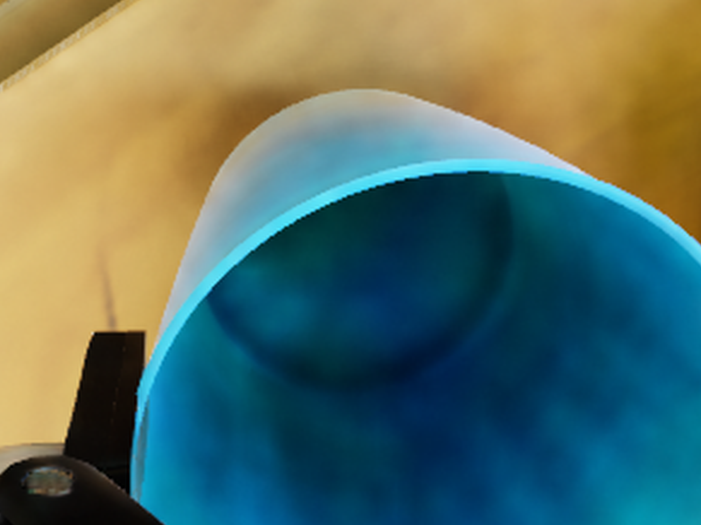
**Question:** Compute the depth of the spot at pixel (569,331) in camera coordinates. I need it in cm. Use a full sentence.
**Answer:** In this image, the depth of the spot at pixel (569,331) is roughly 20.4 centimetres.

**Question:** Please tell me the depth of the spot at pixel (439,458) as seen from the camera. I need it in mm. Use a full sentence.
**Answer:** The z-distance from the camera to the spot at pixel (439,458) is 210 millimetres.

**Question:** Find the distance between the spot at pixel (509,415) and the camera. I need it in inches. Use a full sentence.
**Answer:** The distance from the camera to the spot at pixel (509,415) is 8.2 inches.

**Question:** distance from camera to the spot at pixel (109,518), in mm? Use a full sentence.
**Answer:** From the viewpoint of this photo, the spot at pixel (109,518) is 108 millimetres away.

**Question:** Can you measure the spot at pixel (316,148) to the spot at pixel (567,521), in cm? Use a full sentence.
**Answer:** The 3D distance between the spot at pixel (316,148) and the spot at pixel (567,521) comes to 6.9 centimetres.

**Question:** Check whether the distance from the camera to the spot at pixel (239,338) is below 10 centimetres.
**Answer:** no

